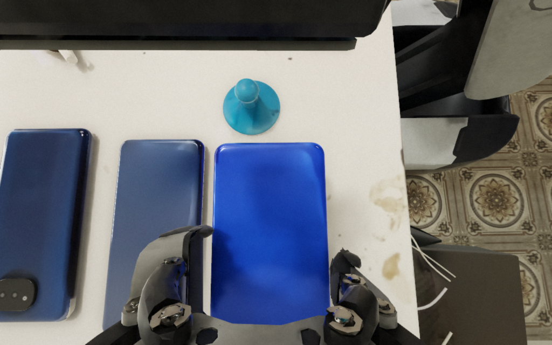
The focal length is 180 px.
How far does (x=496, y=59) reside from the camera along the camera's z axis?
34.3cm

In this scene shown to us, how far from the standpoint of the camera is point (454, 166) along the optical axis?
599 mm

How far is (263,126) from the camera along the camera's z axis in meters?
0.174

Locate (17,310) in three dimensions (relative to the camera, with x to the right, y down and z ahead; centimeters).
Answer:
(-20.7, 11.0, 14.7)

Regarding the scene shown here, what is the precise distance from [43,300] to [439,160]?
32.72 inches

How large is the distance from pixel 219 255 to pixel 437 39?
2.563ft

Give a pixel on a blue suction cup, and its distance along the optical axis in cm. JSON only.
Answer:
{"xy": [257, 111], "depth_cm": 16.7}

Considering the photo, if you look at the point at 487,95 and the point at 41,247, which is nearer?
the point at 41,247

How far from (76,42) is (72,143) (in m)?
0.208

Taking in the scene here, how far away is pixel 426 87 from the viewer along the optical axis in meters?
0.537

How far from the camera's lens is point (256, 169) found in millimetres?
124

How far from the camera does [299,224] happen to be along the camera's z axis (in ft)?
0.394

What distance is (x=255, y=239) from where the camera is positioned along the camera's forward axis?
0.390 ft

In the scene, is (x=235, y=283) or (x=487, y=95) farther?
(x=487, y=95)

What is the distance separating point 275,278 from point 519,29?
1.636ft

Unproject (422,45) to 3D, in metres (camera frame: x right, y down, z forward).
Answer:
(0.444, -0.386, 0.555)

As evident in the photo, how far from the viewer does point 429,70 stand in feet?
1.817
